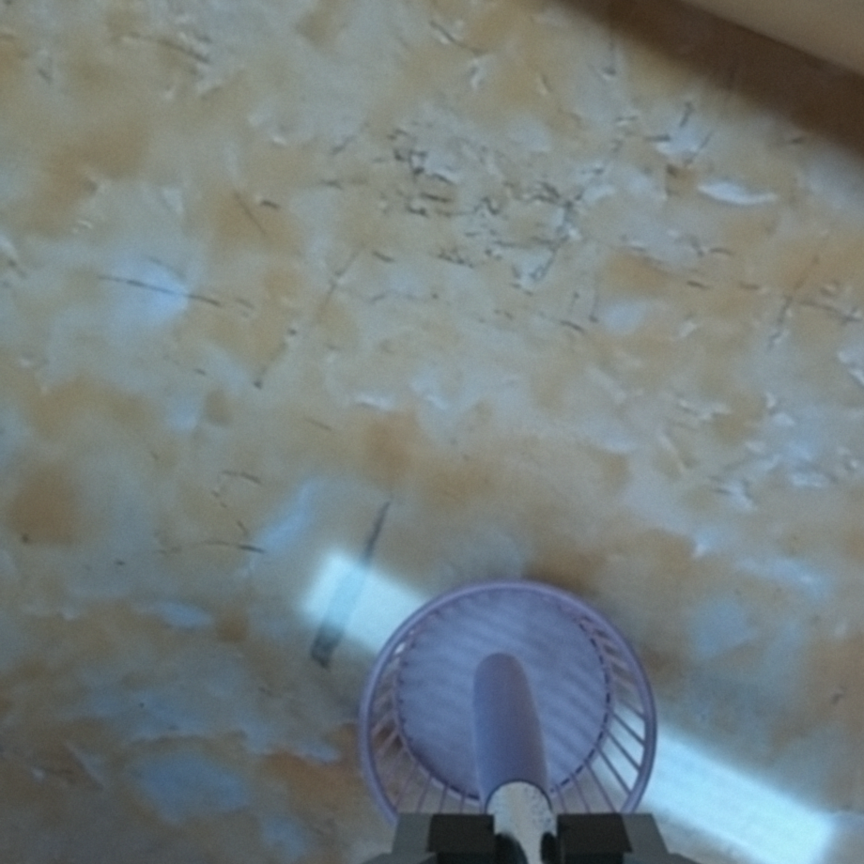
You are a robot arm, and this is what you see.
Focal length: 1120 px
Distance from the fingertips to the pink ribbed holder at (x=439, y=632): 22.1 centimetres.
